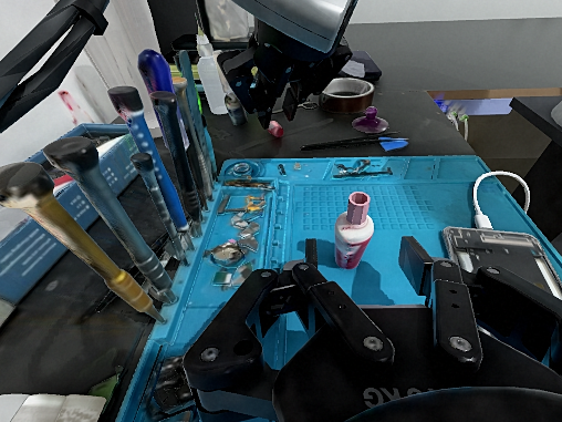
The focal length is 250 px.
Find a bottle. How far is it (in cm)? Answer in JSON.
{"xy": [345, 227], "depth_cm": 16.3}
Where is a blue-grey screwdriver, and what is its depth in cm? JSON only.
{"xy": [74, 162], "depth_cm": 9.1}
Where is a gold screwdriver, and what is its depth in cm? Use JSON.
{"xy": [10, 191], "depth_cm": 7.2}
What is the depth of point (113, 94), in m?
0.115
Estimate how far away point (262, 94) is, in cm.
27.3
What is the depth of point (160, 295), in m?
0.160
